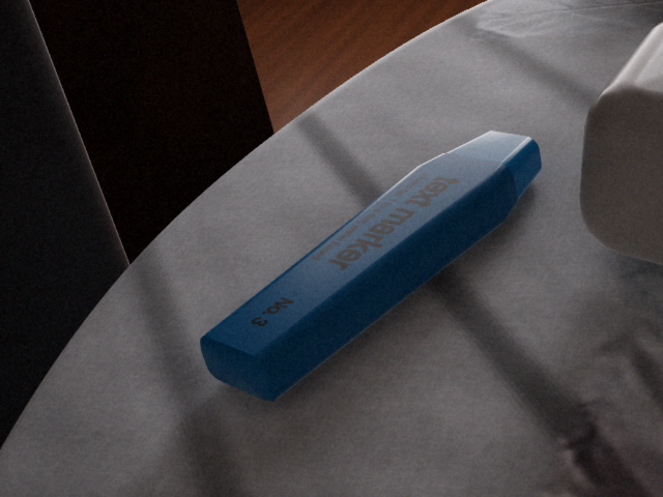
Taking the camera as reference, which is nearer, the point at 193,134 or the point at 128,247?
the point at 128,247

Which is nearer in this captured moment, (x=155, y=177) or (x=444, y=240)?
(x=444, y=240)

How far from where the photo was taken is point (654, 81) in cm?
20.8

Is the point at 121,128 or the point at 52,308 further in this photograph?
the point at 121,128

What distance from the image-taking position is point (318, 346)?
0.708ft

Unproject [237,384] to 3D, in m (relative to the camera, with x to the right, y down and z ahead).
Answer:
(-0.019, 0.027, 0.217)

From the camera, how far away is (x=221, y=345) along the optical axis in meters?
0.21

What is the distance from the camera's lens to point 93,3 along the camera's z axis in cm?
150.7

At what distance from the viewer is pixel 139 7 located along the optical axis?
1.59 metres

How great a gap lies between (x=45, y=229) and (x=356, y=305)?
0.665ft

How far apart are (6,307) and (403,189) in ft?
0.60

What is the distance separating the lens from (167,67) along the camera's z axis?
1.66 metres

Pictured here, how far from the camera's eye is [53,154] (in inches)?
15.52

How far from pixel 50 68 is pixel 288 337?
0.22 metres

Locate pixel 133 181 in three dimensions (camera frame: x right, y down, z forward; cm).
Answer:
(-29.2, -9.8, 159.8)

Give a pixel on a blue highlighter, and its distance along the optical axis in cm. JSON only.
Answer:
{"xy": [340, 307], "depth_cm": 21.9}

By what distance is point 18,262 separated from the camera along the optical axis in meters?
0.38

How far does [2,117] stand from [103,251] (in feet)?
0.23
